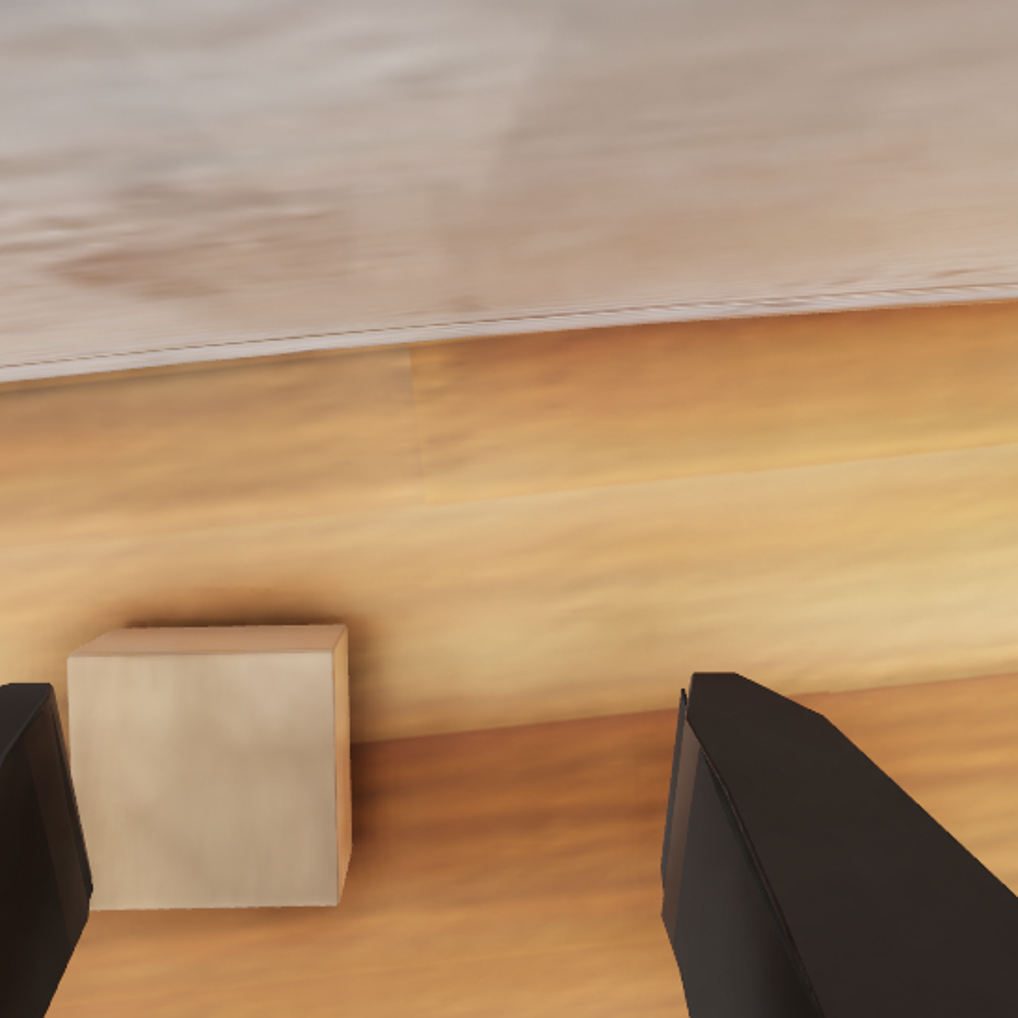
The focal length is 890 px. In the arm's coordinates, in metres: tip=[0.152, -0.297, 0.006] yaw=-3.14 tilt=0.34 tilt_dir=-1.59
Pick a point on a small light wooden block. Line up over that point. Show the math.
Small light wooden block: at (209, 750)
Going straight down, the gripper lands at: (397, 683)
Gap right in the image ~ -0.020 m
Gap up in the image ~ -0.004 m
Image right, in the arm's axes = (cos(yaw), sin(yaw)) = (cos(-3.14), sin(-3.14)) = (-1.000, -0.002)
Image up, in the arm's axes = (-sin(yaw), cos(yaw)) = (0.002, -1.000)
Move = gap right * image right + gap up * image up = -0.020 * (-1.000, -0.002) + (-0.004) * (0.002, -1.000) = (0.020, 0.004) m
Goal = tip + move = (0.152, -0.297) + (0.020, 0.004) = (0.172, -0.293) m
Length of the move = sqrt(0.020**2 + 0.004**2) = 0.02040 m
Lined up before moving (within 0.02 m)? 0.02040 >= 0.02, so no
